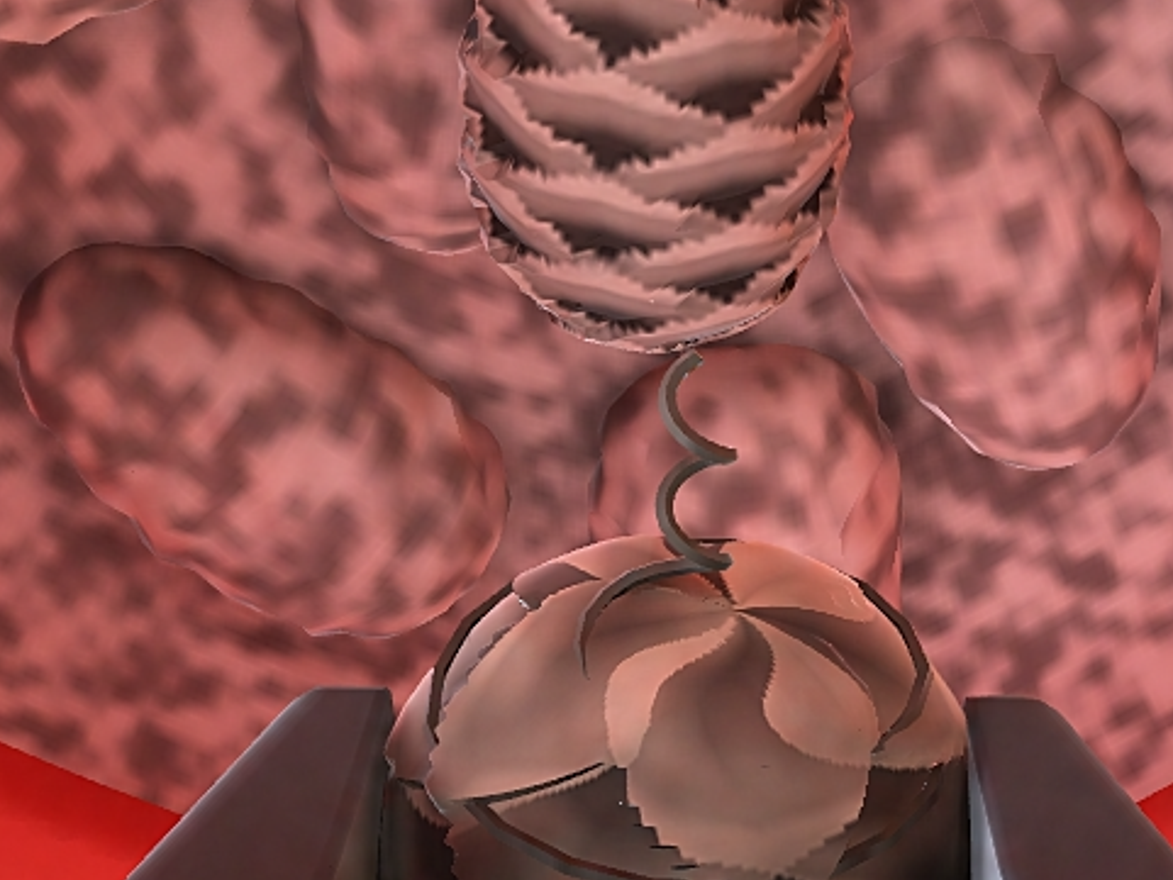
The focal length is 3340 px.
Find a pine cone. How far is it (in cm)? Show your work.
Location: (632, 20)
Endpoints: (459, 70), (850, 70)
Size in the image = 850 − 459 = 391 px
Real size ≈ 2.3 cm
Distance = focal length × real size ÷ size in the image = 3340 × 2.3 ÷ 391 = 19.6 cm
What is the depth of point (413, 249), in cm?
23.2
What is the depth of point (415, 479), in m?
0.236
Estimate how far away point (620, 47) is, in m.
0.188
